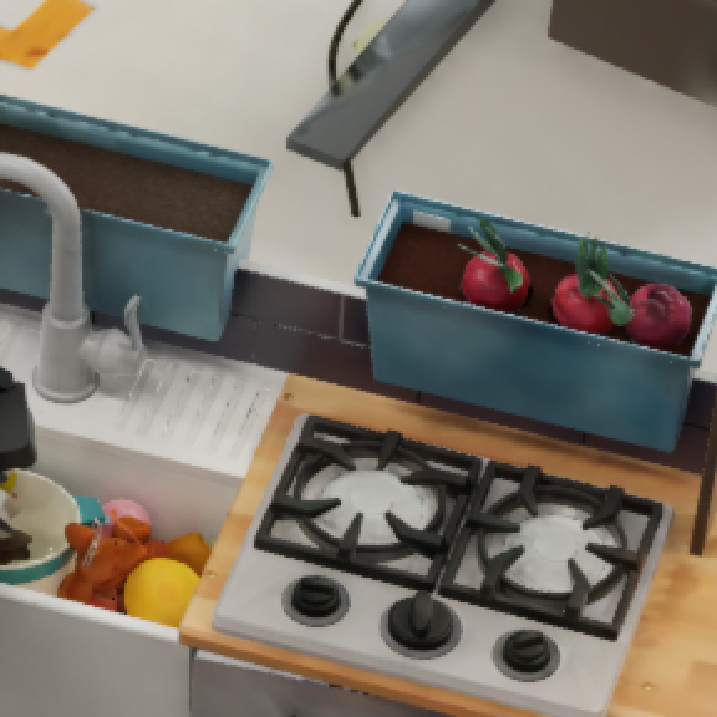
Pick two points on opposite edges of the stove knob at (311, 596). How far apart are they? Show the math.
Physical span ≈ 3.6 cm
Endpoints: (291, 596), (341, 596)
Span in pixels = 341 − 291 = 50 px
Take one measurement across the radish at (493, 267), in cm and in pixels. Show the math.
Physical span ≈ 4.5 cm
Endpoints: (463, 290), (512, 254)
Span in pixels = √((512 − 463)² + (290 − 254)²) = 61 px
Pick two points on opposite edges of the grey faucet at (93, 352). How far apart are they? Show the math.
Physical span ≈ 8.2 cm
Endpoints: (39, 352), (146, 352)
Span in pixels = 146 − 39 = 107 px
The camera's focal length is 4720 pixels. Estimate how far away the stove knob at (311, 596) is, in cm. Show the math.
Distance = focal length × physical span ÷ span in pixels = 4720 × 3.6 ÷ 50 = 339.8 cm
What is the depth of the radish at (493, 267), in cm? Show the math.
Distance = focal length × physical span ÷ span in pixels = 4720 × 4.5 ÷ 61 = 348.2 cm
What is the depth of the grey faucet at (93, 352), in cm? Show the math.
Distance = focal length × physical span ÷ span in pixels = 4720 × 8.2 ÷ 107 = 361.7 cm
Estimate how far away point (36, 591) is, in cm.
350.1
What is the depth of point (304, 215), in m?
4.577
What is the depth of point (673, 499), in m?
3.533
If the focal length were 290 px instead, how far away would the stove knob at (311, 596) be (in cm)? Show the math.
Distance = focal length × physical span ÷ span in pixels = 290 × 3.6 ÷ 50 = 20.9 cm
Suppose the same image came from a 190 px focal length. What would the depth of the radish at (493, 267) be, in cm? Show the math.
Distance = focal length × physical span ÷ span in pixels = 190 × 4.5 ÷ 61 = 14.0 cm
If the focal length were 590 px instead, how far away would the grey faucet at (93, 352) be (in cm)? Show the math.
Distance = focal length × physical span ÷ span in pixels = 590 × 8.2 ÷ 107 = 45.2 cm
